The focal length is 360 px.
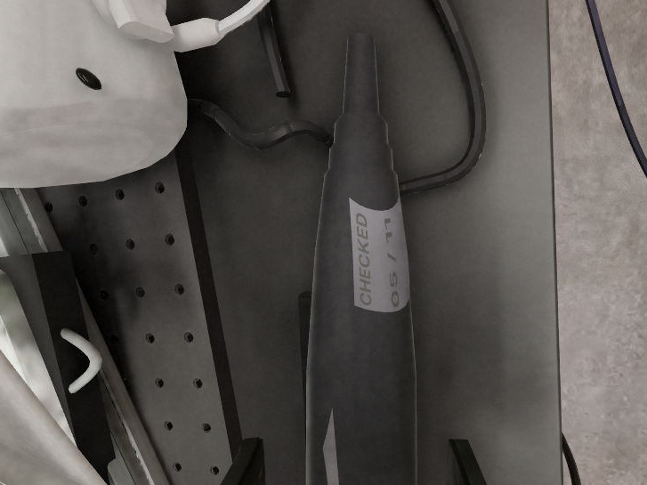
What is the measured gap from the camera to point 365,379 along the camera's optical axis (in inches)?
4.96

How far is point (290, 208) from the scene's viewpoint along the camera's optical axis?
17.6 cm

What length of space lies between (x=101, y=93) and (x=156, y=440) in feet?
0.605

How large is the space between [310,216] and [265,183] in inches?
1.08

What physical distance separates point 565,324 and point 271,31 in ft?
2.922

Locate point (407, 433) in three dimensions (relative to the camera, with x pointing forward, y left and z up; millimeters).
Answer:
(132, -34, -75)

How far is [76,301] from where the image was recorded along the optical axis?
18.6cm

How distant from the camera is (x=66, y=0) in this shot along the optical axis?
4.32 inches

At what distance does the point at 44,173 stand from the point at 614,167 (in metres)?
0.922

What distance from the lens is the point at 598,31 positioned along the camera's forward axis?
0.584 ft

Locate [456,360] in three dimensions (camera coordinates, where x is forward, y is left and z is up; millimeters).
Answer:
(151, -61, -54)

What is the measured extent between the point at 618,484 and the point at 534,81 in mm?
1086

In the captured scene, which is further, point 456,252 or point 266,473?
point 266,473

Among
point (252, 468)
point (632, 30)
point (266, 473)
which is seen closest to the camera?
point (252, 468)

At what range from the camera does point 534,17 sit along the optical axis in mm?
131

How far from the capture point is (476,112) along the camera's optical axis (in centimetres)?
13.5

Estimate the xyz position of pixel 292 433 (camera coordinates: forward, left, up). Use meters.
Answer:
(0.188, 0.015, -0.103)

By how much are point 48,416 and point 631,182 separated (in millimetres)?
954

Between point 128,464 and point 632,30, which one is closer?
point 128,464

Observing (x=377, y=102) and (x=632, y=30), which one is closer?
(x=377, y=102)

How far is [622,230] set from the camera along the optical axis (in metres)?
0.707

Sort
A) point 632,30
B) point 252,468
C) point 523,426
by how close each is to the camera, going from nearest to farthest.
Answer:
point 252,468
point 523,426
point 632,30

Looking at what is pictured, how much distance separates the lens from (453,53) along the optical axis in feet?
0.468
